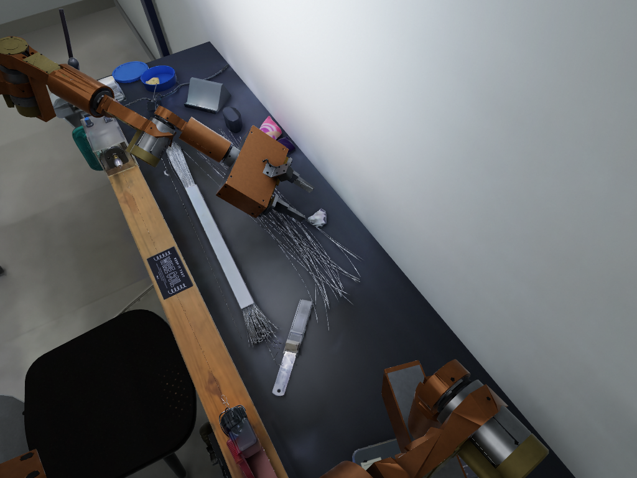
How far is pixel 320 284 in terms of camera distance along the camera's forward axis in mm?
852

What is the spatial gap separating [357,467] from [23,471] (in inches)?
7.64

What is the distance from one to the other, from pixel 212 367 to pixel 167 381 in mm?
488

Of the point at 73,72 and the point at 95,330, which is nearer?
the point at 73,72

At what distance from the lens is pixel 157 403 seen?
43.51 inches

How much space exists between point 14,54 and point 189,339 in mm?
604

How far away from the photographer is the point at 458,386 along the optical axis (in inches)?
15.24

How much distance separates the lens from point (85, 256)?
1.97m

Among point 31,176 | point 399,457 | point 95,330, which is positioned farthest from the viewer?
point 31,176

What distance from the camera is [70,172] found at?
7.527 ft

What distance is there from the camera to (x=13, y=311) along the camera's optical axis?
1824 mm

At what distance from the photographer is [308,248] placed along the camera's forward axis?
2.948ft

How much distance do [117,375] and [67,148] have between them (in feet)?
5.52

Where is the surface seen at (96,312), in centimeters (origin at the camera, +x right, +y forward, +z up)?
(-84.6, 179.7, -28.0)

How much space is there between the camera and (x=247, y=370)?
2.497 ft

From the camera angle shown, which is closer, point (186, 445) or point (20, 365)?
point (186, 445)

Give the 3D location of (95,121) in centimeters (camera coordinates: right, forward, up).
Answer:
(-47.2, 100.1, 25.0)
